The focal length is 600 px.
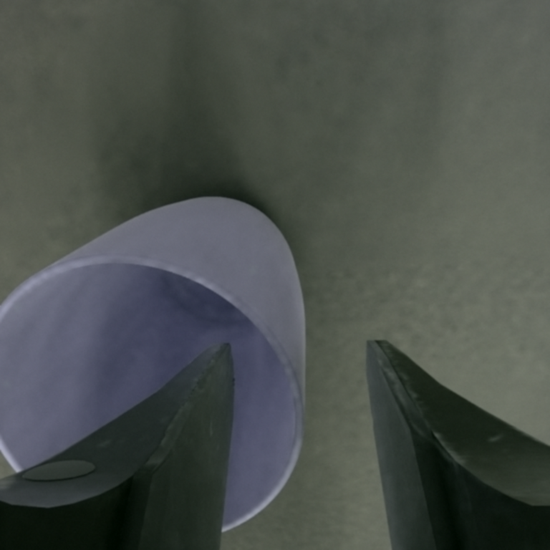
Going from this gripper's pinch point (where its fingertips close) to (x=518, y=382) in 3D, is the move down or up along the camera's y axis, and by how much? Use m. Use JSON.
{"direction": "down", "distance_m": 0.030}

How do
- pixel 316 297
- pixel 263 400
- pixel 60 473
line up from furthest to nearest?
1. pixel 316 297
2. pixel 263 400
3. pixel 60 473

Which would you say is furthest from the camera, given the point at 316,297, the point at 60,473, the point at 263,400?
the point at 316,297

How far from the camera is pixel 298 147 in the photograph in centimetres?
22.3

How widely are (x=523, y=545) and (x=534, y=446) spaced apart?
30mm

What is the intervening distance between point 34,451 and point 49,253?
0.111 meters

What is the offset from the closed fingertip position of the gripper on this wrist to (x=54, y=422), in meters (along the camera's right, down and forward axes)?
(-0.068, 0.028, 0.032)

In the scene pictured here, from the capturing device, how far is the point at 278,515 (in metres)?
0.286

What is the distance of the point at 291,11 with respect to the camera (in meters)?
0.206

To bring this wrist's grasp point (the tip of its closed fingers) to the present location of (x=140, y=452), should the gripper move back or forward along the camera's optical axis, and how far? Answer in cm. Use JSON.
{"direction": "back", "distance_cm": 5.5}

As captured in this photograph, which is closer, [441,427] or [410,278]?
[441,427]

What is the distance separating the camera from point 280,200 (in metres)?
0.231

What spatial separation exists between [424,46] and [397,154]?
0.037 m

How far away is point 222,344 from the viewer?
142mm

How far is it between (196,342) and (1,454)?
0.434 feet

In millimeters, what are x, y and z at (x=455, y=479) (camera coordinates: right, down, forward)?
(22, 25, 74)

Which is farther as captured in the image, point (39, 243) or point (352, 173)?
point (39, 243)

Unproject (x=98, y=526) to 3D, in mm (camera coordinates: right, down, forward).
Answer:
(-18, 25, 60)

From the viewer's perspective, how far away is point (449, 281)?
0.770 ft

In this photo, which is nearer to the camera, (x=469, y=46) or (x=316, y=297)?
(x=469, y=46)

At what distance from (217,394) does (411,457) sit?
0.162 feet

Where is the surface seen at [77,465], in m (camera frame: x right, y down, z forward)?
(-0.025, 0.024, 0.077)

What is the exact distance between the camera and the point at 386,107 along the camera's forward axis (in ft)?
0.702

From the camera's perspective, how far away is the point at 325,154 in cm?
22.3

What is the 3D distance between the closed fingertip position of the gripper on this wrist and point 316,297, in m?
0.107

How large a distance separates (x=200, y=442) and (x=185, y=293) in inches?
5.63

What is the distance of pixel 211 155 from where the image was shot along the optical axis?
228 mm
